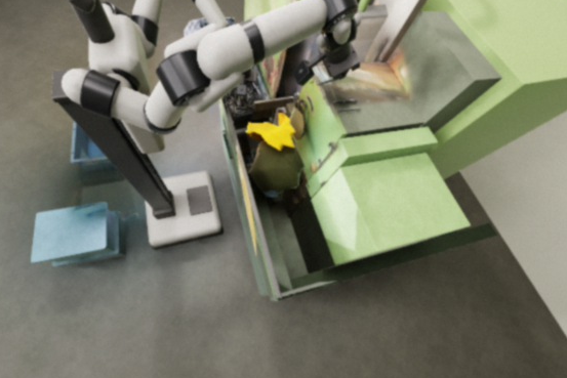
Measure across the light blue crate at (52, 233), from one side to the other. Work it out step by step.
Real size ≈ 30.2 cm
Edges: (67, 208), (76, 258)
Size in pixels = √((76 - 67)² + (258 - 208)²) = 51 px
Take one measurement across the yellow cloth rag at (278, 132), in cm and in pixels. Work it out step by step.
Real size ≈ 13.8 cm
Edges: (256, 140), (293, 127)
Size in pixels = √((293 - 256)² + (140 - 127)²) = 39 px
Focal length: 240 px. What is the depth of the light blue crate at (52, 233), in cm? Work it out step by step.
Distance = focal length × real size / size in pixels = 240 × 30.2 / 51 = 142.1 cm
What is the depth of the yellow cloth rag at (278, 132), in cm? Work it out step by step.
Distance = focal length × real size / size in pixels = 240 × 13.8 / 39 = 84.9 cm
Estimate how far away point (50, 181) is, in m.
1.828
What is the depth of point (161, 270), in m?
1.649
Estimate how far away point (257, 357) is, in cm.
150.2
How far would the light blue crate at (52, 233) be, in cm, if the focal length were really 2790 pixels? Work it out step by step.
Distance = focal length × real size / size in pixels = 2790 × 30.2 / 51 = 1652.1 cm
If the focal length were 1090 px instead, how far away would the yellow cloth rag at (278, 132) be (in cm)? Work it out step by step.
Distance = focal length × real size / size in pixels = 1090 × 13.8 / 39 = 385.7 cm
